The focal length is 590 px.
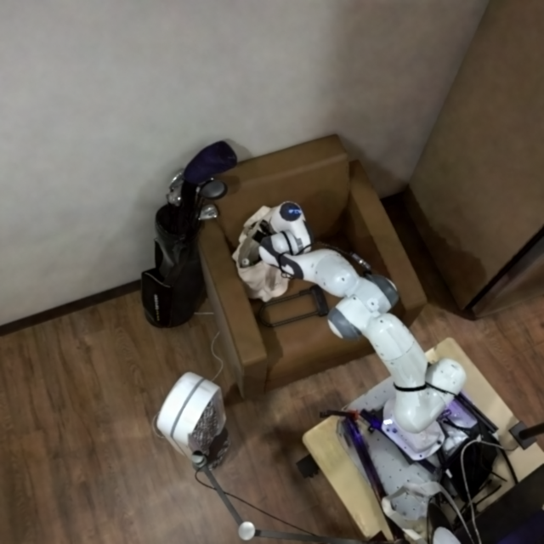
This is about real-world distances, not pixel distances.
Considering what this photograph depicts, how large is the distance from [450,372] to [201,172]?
1053 millimetres

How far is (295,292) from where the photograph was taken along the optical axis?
251.6cm

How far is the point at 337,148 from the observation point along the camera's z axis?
2368 mm

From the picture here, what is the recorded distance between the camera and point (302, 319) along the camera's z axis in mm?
2470

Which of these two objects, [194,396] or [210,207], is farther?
[210,207]

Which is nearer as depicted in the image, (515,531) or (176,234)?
(515,531)

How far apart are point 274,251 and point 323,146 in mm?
667

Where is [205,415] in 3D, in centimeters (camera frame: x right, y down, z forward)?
(-21.4, 45.8, 190.1)

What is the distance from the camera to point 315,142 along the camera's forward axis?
237.6 centimetres

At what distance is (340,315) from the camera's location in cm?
166.6

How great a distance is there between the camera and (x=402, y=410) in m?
1.675

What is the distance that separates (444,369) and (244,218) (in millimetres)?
1027

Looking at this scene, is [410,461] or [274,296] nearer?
[410,461]

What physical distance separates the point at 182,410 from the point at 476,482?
993 millimetres

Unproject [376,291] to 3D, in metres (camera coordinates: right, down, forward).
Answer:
(0.293, 0.054, 1.670)

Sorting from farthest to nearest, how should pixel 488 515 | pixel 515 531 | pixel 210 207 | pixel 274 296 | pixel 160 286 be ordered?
1. pixel 160 286
2. pixel 274 296
3. pixel 210 207
4. pixel 515 531
5. pixel 488 515

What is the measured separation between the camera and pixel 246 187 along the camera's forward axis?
229.7cm

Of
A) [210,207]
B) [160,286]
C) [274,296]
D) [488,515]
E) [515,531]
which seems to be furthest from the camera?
[160,286]

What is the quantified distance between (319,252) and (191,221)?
27.16 inches

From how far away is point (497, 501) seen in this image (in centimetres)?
164.8

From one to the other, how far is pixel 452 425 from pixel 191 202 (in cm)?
121.4

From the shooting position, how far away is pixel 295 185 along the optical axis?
2.349 meters

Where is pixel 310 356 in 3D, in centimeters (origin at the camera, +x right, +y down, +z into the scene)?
(16.0, 34.9, 245.5)
